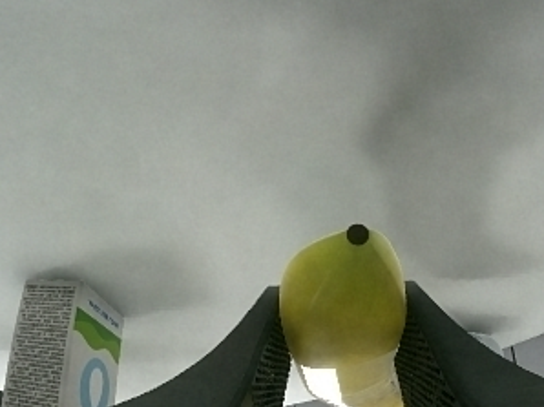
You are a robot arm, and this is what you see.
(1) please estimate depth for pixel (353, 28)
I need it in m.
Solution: About 0.096 meters from the camera.
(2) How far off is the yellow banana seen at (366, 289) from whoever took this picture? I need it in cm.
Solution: I'd say 7.9 centimeters.
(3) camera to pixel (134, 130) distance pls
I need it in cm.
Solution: About 12.6 centimeters from the camera.
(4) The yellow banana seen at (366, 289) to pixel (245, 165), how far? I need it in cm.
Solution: 7.3 centimeters or so.
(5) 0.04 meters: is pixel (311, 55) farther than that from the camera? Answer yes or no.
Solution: Yes.
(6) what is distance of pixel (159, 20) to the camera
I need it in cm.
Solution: It's roughly 9.4 centimeters from the lens.
